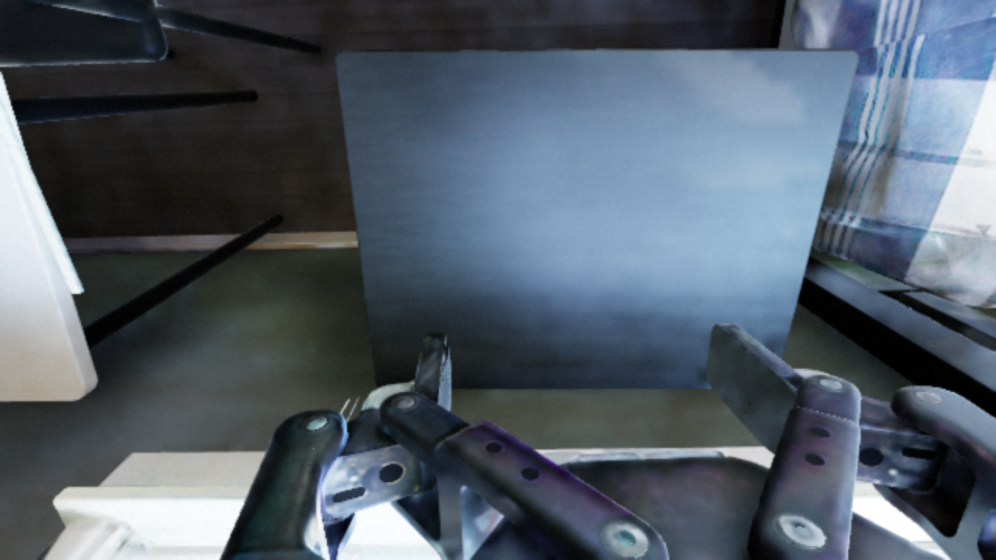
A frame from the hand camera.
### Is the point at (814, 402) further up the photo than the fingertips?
No.

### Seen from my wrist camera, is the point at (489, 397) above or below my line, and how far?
24.6 cm down in the wrist view.

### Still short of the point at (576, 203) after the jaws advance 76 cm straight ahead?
No

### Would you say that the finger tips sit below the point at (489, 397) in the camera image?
No.

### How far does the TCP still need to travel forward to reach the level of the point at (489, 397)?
34.3 cm.

